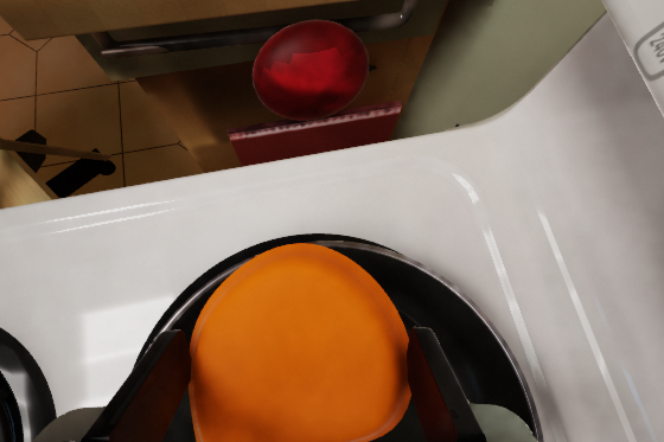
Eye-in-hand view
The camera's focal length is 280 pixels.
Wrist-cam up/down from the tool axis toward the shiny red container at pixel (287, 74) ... up
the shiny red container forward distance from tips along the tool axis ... 13.0 in
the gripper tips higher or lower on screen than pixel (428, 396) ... higher
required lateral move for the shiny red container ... left
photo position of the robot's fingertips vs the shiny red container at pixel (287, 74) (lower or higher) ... lower
